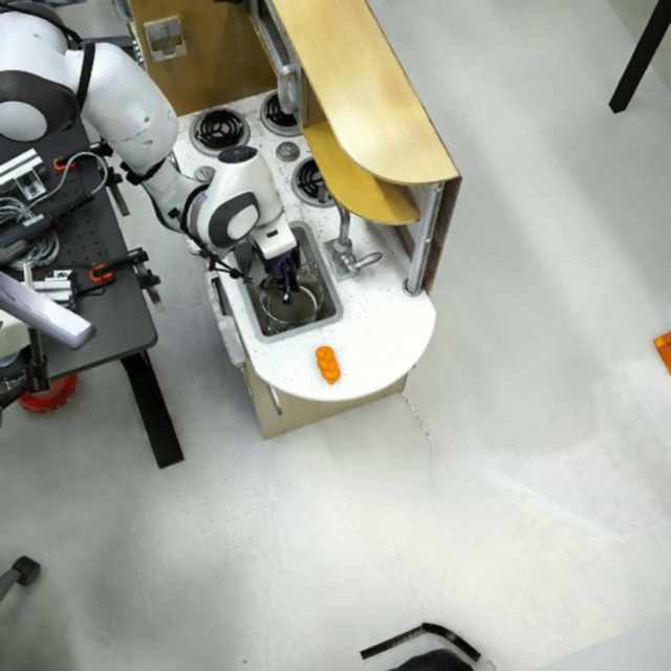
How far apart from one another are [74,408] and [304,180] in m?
0.905

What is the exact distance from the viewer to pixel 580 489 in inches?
81.16

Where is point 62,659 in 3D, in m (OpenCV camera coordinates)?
(-0.637, 0.757, 1.871)

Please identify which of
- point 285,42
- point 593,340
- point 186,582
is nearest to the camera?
point 285,42

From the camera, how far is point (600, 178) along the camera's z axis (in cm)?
246.3

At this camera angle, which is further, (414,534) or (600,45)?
(600,45)

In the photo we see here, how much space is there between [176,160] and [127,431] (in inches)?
28.74

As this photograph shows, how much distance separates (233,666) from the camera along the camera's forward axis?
6.144 ft

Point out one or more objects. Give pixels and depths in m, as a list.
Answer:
- faucet (334, 254): 1.624 m
- grey cable (27, 213): 1.518 m

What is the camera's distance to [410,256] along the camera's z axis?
1.668 m

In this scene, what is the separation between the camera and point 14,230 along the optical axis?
4.797 feet

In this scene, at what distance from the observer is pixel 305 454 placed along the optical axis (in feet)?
6.844

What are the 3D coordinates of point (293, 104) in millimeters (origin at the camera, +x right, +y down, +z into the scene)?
(-79, -430, 1493)

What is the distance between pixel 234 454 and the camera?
2.083 m

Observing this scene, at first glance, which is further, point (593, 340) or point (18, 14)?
point (593, 340)

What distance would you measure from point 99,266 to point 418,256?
595 mm

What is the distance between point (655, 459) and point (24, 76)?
1765 millimetres

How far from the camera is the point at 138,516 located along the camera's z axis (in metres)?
2.012
